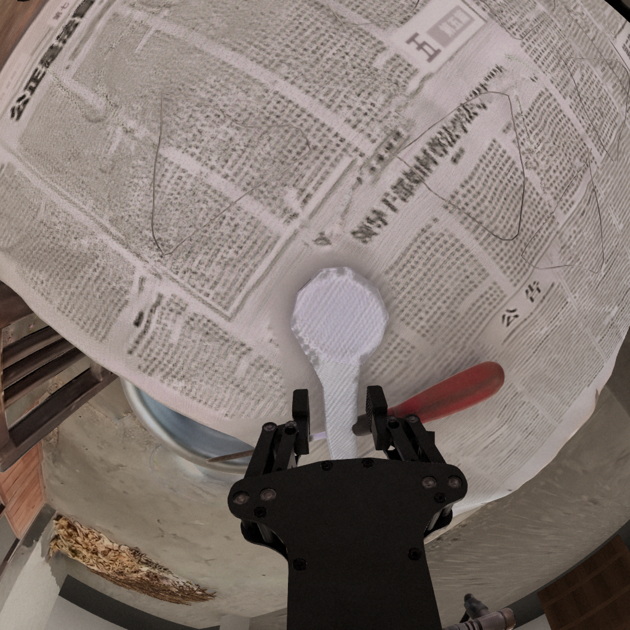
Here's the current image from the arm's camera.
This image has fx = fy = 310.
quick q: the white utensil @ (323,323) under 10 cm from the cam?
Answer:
no
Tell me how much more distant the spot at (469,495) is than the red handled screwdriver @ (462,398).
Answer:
5 cm
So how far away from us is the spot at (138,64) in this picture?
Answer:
11 cm
